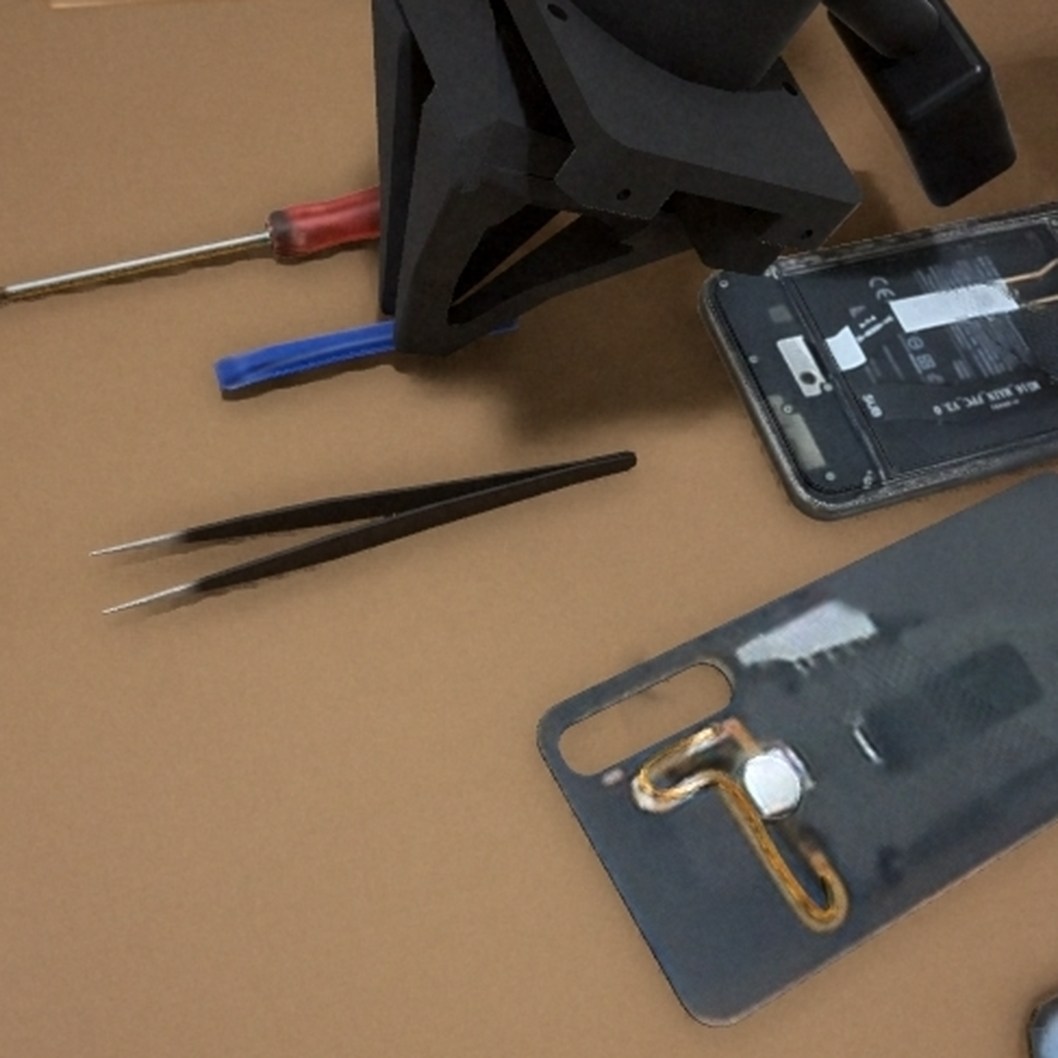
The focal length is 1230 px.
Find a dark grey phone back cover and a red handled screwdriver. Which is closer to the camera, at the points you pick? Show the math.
Dark grey phone back cover: pixel (728, 867), depth ≈ 24.7 cm
Red handled screwdriver: pixel (316, 218), depth ≈ 30.1 cm
Compare the depths: 24.7 < 30.1
Closer to the camera: dark grey phone back cover
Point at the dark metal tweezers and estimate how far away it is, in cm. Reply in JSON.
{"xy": [450, 498], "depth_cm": 27.8}
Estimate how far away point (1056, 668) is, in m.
0.283
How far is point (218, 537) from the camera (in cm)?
26.3
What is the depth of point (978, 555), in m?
0.295
